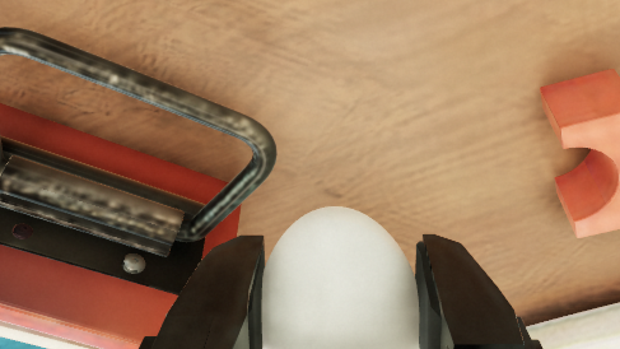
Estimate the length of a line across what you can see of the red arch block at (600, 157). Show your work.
Actual size ~ 6.5 cm
Edges: (587, 75), (612, 230)
Size in pixels = sqrt((612 - 587)**2 + (230 - 75)**2) = 157 px
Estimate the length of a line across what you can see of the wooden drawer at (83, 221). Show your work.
Actual size ~ 9.1 cm
Edges: (43, 347), (132, 68)
Size in pixels = sqrt((132 - 43)**2 + (347 - 68)**2) = 293 px
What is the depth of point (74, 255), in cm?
21.0
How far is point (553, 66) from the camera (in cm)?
24.5
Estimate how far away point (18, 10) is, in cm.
22.7
